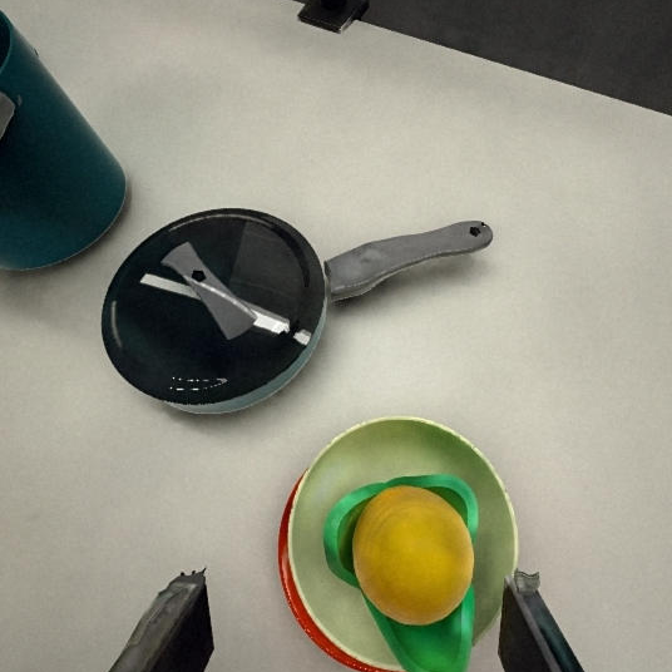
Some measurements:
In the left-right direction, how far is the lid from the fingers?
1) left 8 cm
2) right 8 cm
1)

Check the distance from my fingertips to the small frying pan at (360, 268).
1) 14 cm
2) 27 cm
1)

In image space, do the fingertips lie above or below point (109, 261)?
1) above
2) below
2)

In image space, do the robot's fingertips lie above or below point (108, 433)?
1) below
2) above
1)

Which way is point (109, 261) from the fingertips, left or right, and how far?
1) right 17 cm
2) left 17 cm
2)

